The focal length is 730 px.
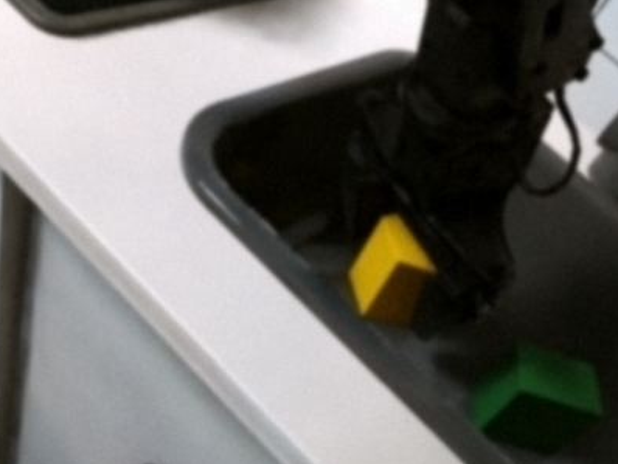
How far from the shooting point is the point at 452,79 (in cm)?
22.5

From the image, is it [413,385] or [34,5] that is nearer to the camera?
[413,385]

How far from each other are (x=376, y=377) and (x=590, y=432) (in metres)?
0.157

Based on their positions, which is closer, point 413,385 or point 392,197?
point 413,385

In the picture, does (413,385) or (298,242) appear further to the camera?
(298,242)

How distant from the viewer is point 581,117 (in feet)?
1.300

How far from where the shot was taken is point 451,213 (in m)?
0.269

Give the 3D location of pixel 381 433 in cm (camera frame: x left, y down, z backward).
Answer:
(-2.2, 6.0, -21.3)

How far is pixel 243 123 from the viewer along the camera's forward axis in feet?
0.947

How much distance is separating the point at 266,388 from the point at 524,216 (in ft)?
0.648

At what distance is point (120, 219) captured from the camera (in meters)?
0.237

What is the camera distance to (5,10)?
0.289 meters

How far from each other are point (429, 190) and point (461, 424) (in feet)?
0.275

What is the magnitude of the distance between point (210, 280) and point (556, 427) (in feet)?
0.528

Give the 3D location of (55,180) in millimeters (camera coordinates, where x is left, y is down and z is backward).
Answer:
(79, -15, -239)

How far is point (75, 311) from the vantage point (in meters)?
0.283

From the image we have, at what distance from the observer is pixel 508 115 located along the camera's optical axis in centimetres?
23.6

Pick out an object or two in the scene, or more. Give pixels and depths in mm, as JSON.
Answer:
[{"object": "green block", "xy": [565, 405], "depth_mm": 282}]
